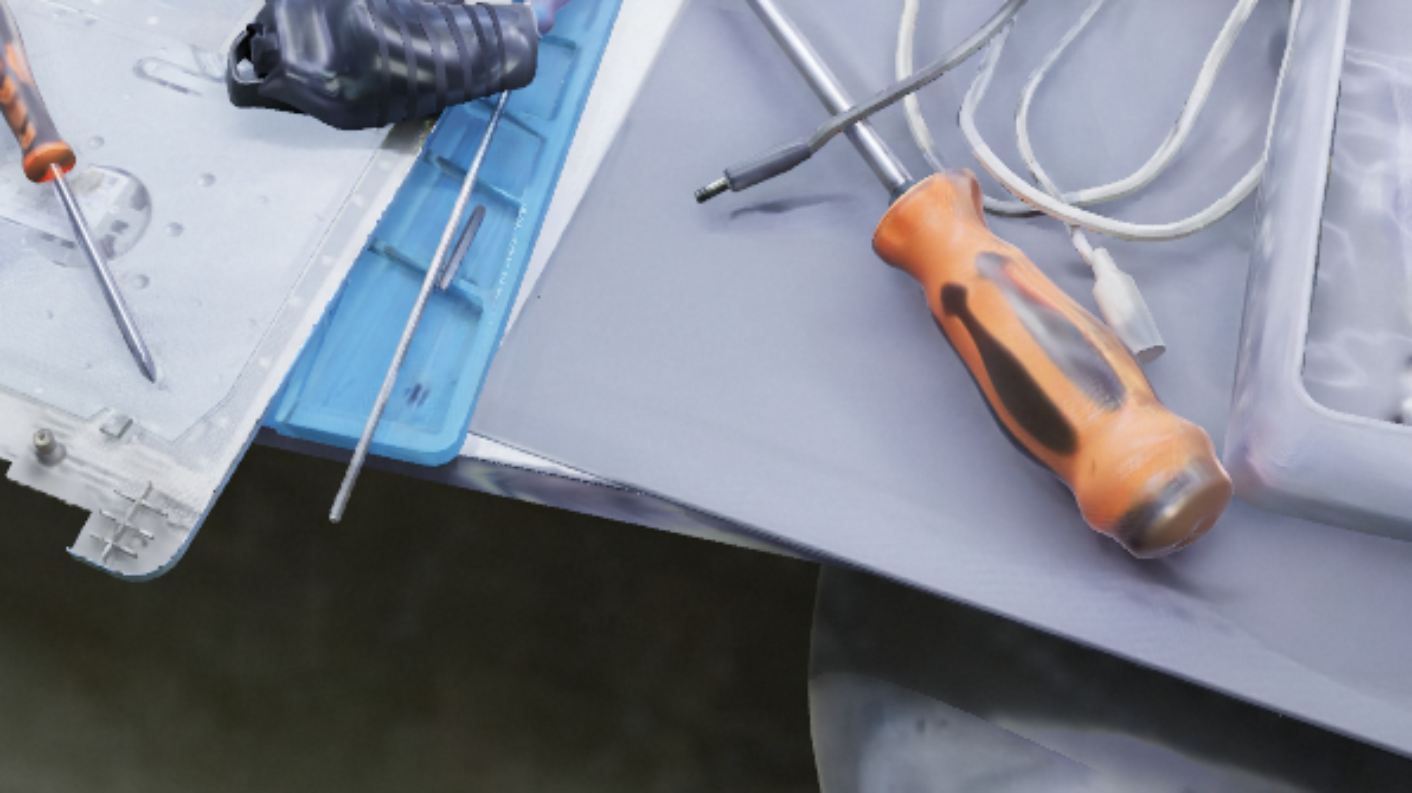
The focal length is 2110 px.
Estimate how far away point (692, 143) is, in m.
0.60
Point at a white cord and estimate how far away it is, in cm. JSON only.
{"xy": [1121, 230], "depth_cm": 56.0}
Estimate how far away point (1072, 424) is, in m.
0.50
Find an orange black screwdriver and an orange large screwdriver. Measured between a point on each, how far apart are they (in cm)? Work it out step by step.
Orange black screwdriver: pixel (36, 143), depth ≈ 58.3 cm
Orange large screwdriver: pixel (927, 226), depth ≈ 54.5 cm
Offset in the image plane ≈ 24.2 cm
Depth offset = 58.3 − 54.5 = 3.8 cm
Straight-line distance = √(offset in the image plane² + depth offset²) = √(24.2² + 3.8²) = 24.5 cm
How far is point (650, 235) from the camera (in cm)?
58.1
